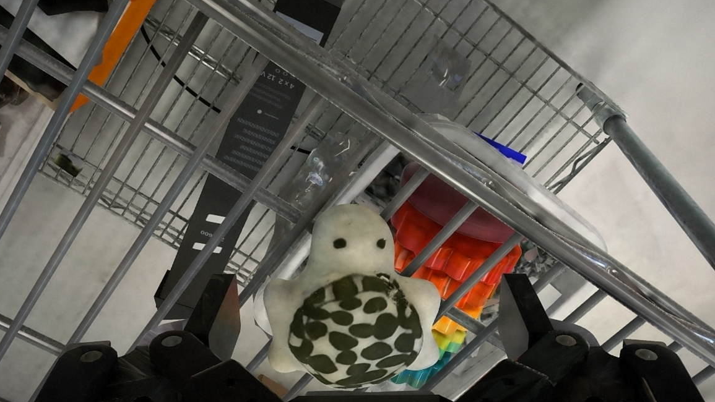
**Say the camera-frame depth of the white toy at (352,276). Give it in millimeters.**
195 millimeters

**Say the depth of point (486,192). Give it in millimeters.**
197 millimeters

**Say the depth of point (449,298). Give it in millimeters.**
222 millimeters

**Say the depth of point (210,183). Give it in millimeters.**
735 millimeters

